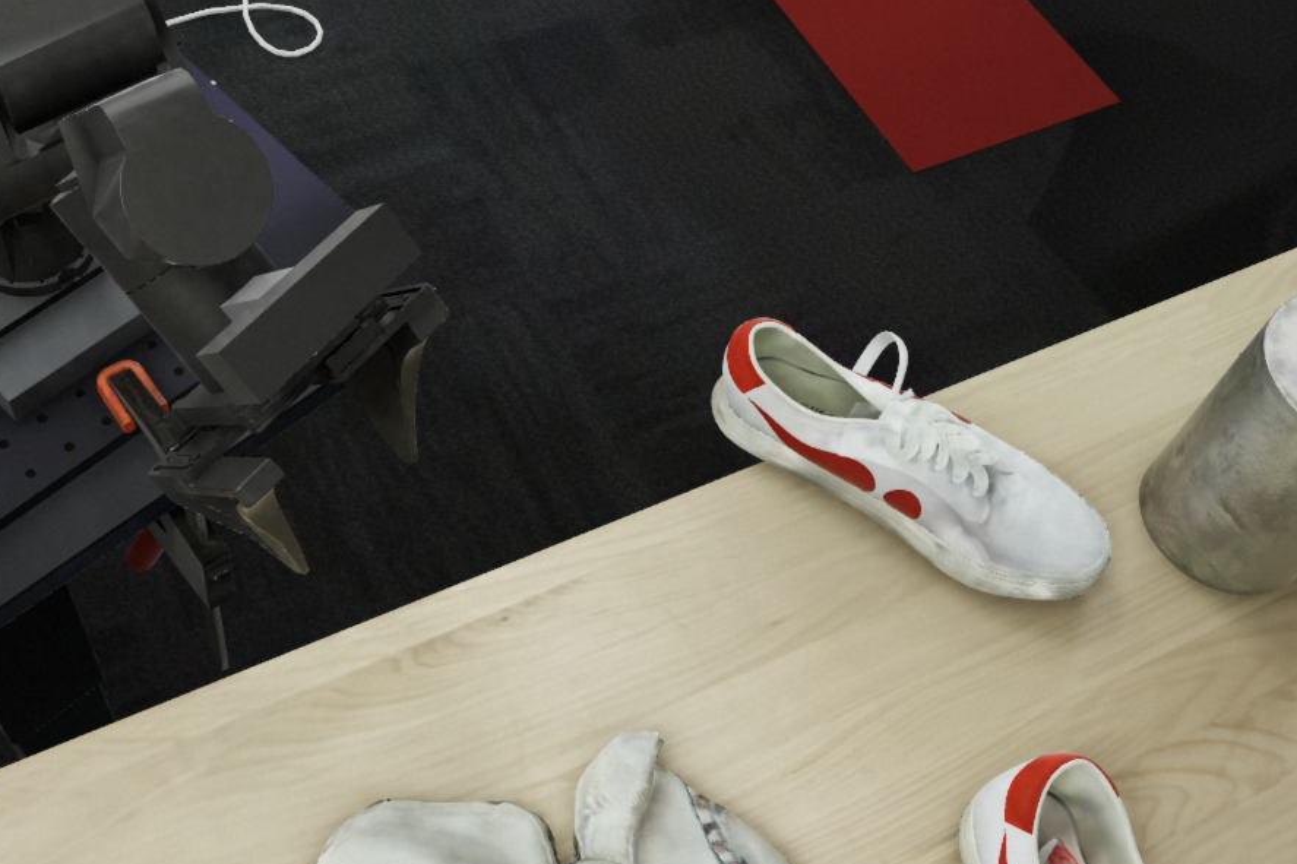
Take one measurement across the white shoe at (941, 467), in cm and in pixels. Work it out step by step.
True size ~ 23.6 cm
Opposite edges: (731, 337), (1105, 569)
Apparent size = sqrt((1105 - 731)**2 + (569 - 337)**2) = 440 px
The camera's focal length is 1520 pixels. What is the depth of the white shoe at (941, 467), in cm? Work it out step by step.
Distance = focal length * true size / apparent size = 1520 * 23.6 / 440 = 81.5 cm
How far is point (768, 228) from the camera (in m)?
2.14
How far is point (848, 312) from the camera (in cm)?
207.2
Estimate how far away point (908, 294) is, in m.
2.10
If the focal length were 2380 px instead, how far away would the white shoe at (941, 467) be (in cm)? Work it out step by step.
Distance = focal length * true size / apparent size = 2380 * 23.6 / 440 = 127.7 cm
